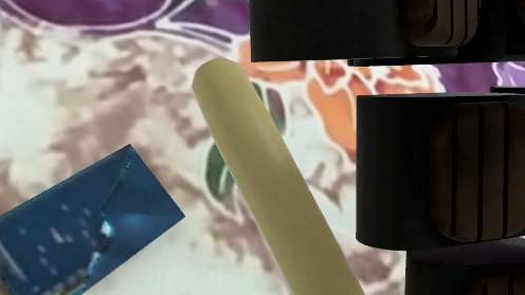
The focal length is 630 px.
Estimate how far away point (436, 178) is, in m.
0.079
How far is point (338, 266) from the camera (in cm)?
9.5
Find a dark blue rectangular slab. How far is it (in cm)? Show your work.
Pixel: (70, 257)
Edge pixels: (2, 281), (150, 170)
Span in pixels = √((150 - 2)² + (281 - 170)²) = 185 px
True span ≈ 5.3 cm
Depth = focal length · true span / span in pixels = 630 · 5.3 / 185 = 18.0 cm
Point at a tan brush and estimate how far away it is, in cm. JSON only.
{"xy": [270, 202], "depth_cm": 9.7}
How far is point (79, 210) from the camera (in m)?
0.184
